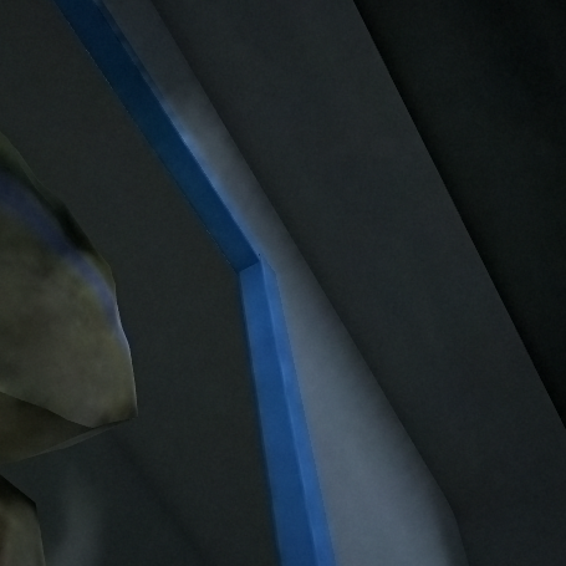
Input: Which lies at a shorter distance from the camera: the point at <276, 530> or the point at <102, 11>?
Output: point at <276, 530>
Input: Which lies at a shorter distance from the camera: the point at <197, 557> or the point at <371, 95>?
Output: point at <371, 95>
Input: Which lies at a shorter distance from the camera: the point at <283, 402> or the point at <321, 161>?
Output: point at <283, 402>
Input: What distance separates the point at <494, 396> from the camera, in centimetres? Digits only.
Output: 38
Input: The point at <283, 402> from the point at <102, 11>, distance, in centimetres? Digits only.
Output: 13
